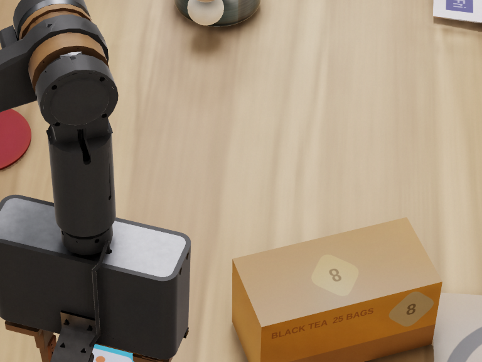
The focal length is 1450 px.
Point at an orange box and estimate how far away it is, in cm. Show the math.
Pixel: (293, 285)
Edge pixels: (233, 325), (439, 276)
Size in pixels = sqrt((439 - 233)^2 + (325 - 276)^2) = 212 px
True size ≈ 17.0 cm
Depth = focal length * true size / size in pixels = 1450 * 17.0 / 212 = 116.3 cm
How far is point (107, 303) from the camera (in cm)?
102.6
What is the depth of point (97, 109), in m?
0.931
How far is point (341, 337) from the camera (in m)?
1.139
